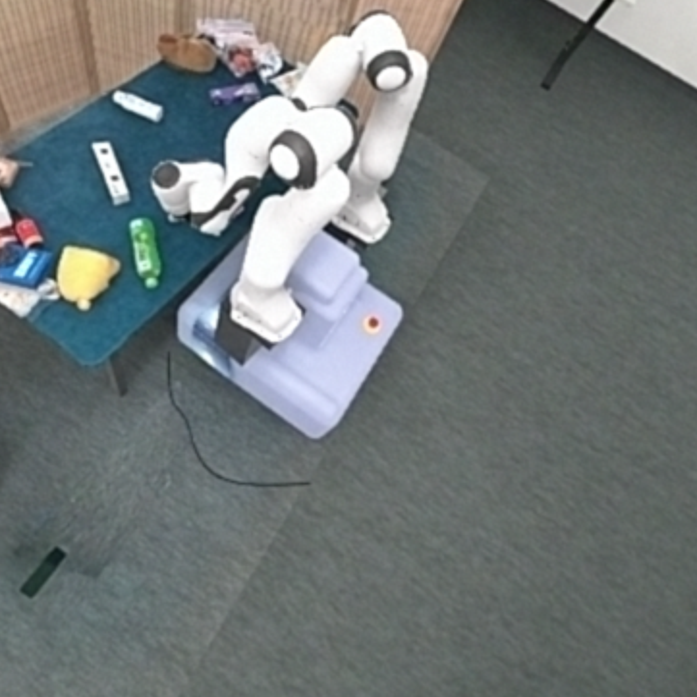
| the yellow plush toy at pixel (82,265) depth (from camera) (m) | 1.38 |
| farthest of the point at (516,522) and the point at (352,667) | point at (516,522) |
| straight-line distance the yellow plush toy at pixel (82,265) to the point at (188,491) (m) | 1.03 |
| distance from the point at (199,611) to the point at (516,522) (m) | 1.33 |
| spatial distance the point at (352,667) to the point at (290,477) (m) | 0.67 |
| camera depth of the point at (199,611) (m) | 1.95 |
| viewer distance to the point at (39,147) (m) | 1.54 |
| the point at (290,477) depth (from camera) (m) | 2.20 |
